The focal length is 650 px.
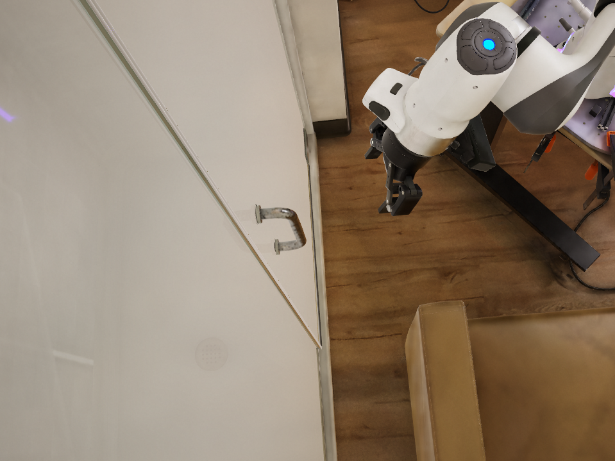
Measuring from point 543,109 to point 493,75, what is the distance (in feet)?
0.34

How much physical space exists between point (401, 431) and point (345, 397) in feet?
0.67

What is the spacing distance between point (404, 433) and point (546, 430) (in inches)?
23.13

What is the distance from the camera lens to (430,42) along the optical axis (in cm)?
247.5

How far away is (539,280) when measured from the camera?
85.05 inches

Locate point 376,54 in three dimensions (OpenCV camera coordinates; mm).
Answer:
(265, -672, 2483)

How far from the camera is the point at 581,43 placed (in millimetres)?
788

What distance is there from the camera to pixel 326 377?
6.845 feet

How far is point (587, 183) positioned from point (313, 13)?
46.15 inches

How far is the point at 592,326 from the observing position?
1629 millimetres

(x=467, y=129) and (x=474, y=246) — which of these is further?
(x=474, y=246)

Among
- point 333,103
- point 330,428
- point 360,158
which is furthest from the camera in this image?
point 360,158

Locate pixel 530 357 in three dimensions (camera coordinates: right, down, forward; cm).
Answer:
(55.8, 31.8, 161.5)

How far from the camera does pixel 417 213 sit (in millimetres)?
2273

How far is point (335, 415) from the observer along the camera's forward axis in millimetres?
2094

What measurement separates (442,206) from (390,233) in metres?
0.21

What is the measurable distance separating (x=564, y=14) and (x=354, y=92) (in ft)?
3.25

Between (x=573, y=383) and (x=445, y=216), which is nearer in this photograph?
(x=573, y=383)

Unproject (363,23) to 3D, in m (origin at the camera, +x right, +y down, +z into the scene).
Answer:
(0.218, -0.807, 2.531)

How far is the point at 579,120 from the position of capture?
1.47m

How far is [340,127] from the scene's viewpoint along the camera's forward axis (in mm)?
2335

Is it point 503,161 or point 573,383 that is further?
point 503,161

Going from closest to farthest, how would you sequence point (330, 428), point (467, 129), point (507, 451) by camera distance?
point (467, 129), point (507, 451), point (330, 428)
